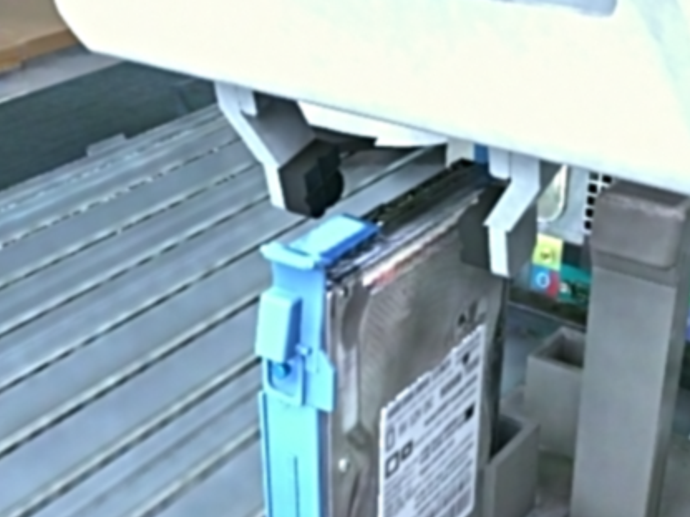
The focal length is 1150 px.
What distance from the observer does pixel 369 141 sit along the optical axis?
753 millimetres

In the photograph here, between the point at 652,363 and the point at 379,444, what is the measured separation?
109mm

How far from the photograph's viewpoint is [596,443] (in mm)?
412

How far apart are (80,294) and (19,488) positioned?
0.180 m

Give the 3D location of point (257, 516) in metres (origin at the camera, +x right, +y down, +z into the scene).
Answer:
(-0.035, 0.103, 0.455)

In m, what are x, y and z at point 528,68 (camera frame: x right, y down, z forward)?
(0.040, -0.041, 0.251)

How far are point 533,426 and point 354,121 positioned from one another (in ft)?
1.228

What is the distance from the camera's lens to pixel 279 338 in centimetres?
29.8

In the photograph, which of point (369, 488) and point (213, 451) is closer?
point (369, 488)

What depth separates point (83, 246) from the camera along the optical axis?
2.212ft

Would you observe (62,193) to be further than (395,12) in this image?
Yes

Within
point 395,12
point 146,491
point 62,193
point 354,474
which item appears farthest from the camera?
point 62,193

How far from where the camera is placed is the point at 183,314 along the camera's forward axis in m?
0.595

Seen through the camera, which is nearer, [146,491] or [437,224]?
[437,224]

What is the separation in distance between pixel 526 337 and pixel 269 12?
0.321m

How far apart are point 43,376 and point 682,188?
37.3 cm

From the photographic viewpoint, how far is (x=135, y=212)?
70.5 centimetres

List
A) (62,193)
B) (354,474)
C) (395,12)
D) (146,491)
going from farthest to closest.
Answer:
(62,193) > (146,491) > (354,474) > (395,12)

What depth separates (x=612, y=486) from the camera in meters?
0.415

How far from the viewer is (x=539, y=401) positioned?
1.541 feet

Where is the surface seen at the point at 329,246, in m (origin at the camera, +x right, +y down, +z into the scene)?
(-0.004, -0.003, 0.308)

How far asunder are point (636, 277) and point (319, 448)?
0.415 feet

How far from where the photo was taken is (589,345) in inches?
15.64
